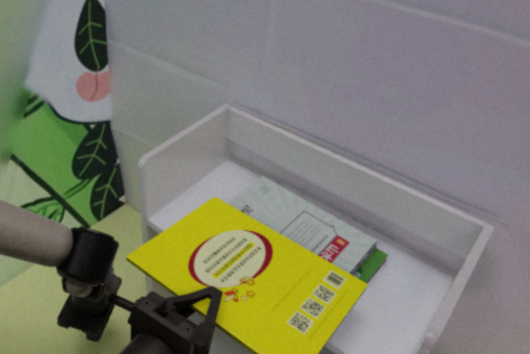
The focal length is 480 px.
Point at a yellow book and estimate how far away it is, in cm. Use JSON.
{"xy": [271, 280], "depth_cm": 53.7}
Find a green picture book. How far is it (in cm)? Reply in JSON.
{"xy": [378, 258], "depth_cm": 63.5}
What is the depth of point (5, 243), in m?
0.545
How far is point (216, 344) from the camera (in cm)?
84.0
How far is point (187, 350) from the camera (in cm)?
41.1
